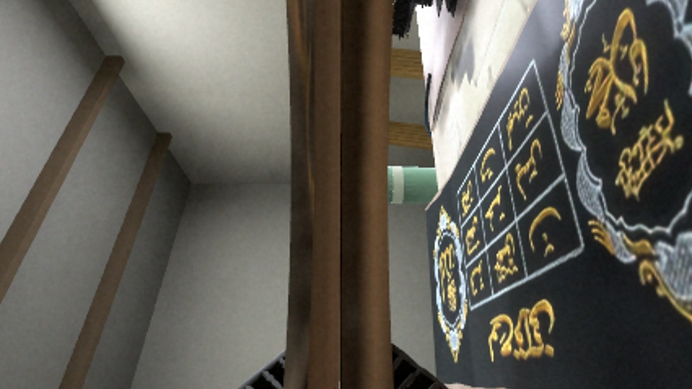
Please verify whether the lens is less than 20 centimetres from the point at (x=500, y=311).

No.

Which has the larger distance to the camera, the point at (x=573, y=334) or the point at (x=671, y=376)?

The point at (x=573, y=334).

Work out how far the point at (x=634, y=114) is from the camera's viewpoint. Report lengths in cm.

16.7 centimetres.

